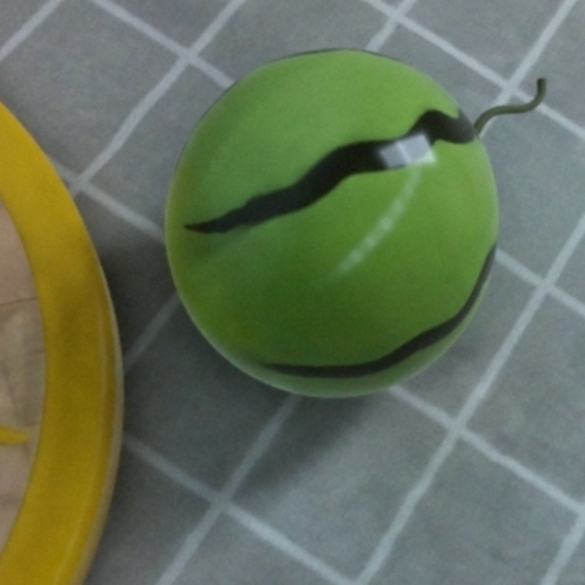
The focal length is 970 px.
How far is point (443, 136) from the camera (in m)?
0.193
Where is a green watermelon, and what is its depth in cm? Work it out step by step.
Location: (390, 192)
Opposite edges: (281, 389), (382, 53)
Size in pixels = sqrt((382 - 281)**2 + (389 - 53)**2) = 351 px
Actual size ~ 7.2 cm
Distance from the camera = focal length * actual size / size in pixels = 970 * 7.2 / 351 = 19.9 cm
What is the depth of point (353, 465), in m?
0.240
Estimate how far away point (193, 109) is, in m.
0.262
